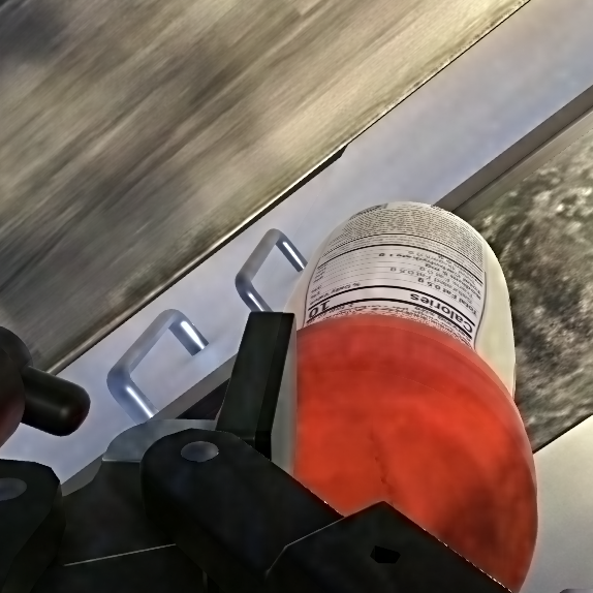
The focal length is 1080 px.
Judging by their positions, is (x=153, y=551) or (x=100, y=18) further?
(x=100, y=18)

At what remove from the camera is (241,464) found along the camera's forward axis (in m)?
0.110

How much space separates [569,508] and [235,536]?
0.489m

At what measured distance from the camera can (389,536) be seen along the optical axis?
0.091 meters

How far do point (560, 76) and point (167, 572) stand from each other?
452 millimetres

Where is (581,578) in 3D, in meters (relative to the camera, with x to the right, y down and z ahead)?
(0.149, 0.147, 0.568)

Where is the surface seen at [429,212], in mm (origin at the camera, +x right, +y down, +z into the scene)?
(43, -27, 349)

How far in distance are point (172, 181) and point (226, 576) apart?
48.05 inches

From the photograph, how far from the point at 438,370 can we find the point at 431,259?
0.277 ft

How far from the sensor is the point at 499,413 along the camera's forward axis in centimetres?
21.9

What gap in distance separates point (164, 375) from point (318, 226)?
146mm

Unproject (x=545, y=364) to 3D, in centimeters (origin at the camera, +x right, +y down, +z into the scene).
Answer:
(9.0, 2.4, 38.5)

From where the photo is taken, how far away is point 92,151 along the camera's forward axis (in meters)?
1.305

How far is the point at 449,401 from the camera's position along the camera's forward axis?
8.35 inches

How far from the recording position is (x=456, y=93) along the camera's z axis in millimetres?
794

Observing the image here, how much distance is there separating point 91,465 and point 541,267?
0.677 feet

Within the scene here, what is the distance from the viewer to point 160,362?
0.686 m

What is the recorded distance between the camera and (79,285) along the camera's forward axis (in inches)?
53.52

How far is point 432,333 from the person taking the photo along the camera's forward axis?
0.777ft
